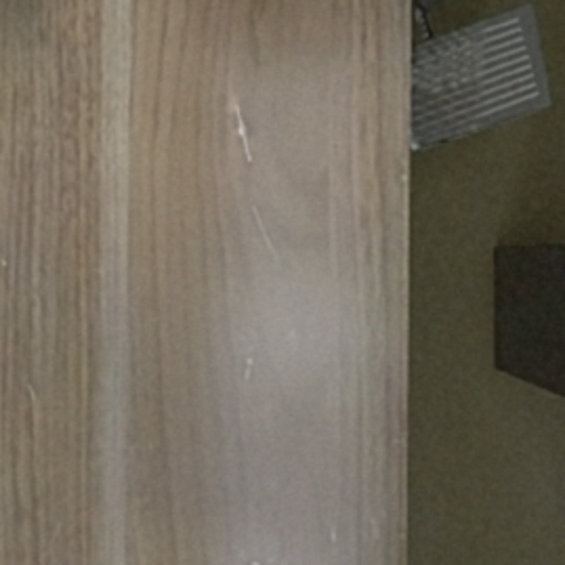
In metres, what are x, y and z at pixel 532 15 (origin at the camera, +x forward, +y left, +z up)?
(0.941, -0.207, 0.222)

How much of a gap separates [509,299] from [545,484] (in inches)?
9.27

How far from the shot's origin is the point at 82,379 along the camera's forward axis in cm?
43.1

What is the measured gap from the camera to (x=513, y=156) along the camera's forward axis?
1.312 m

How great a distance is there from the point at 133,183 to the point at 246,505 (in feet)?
0.432

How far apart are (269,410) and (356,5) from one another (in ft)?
0.525

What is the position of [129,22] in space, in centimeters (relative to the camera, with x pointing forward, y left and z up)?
(42.9, 6.0, 10.1)

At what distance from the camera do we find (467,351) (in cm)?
131.5

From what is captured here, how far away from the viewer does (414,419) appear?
1.314 meters

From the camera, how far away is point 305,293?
434 millimetres

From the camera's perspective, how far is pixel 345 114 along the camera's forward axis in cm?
43.3

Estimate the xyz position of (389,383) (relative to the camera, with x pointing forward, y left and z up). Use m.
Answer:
(0.436, -0.041, -0.039)

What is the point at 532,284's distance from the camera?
1.144 meters

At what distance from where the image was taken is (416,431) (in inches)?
51.74

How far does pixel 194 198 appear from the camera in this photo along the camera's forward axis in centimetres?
43.1

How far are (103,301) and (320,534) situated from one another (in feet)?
0.402

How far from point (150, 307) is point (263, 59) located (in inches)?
4.15

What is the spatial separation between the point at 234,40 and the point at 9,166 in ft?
0.328
